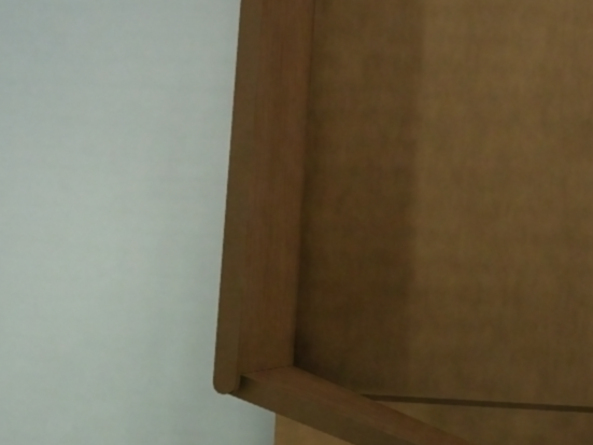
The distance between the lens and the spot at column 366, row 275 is 16.9 centimeters.
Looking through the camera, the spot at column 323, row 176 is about 17.2 centimeters away.
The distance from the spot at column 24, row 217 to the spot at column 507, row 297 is 8.7 centimeters.
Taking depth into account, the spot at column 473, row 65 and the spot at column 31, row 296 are 8.8 centimeters apart.
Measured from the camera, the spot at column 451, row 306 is 16.7 centimeters away.
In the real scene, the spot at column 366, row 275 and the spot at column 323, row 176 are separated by 1.9 centimeters, point to point.
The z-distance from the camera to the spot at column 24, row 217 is 18.1 centimeters.
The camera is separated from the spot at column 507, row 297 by 16.6 centimeters.
